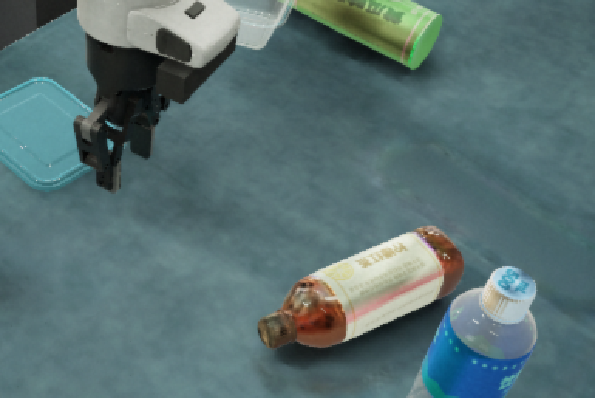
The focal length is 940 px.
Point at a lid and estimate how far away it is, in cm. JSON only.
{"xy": [48, 164], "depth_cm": 93.4}
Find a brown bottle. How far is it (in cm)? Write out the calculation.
Position in the image: (374, 277)
Endpoints: (359, 254), (389, 320)
Span in pixels = sqrt((389 - 359)^2 + (320 - 254)^2) = 72 px
Actual span ≈ 6.3 cm
Depth = focal length * actual span / span in pixels = 940 * 6.3 / 72 = 82.2 cm
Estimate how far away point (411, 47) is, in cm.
106.2
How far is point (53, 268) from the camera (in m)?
0.857
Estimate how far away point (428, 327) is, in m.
0.850
